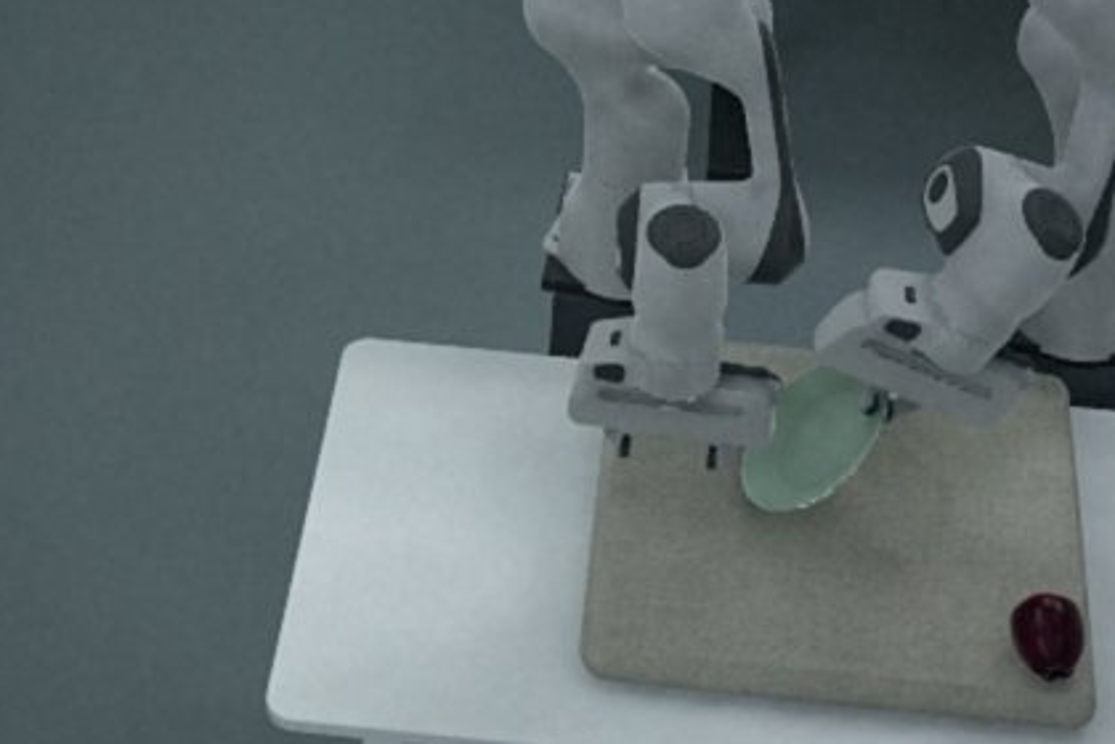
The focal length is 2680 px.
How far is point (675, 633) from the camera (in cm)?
251.8
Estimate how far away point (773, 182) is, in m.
2.520
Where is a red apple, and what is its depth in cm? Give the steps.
Position in the image: (1060, 647)
Endpoints: (1036, 593), (1060, 677)
Apparent size = sqrt((1060 - 1036)^2 + (677 - 593)^2) = 87 px
Real size ≈ 8.0 cm
Depth = focal length * real size / apparent size = 2680 * 8.0 / 87 = 246.4 cm
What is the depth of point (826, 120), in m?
4.442
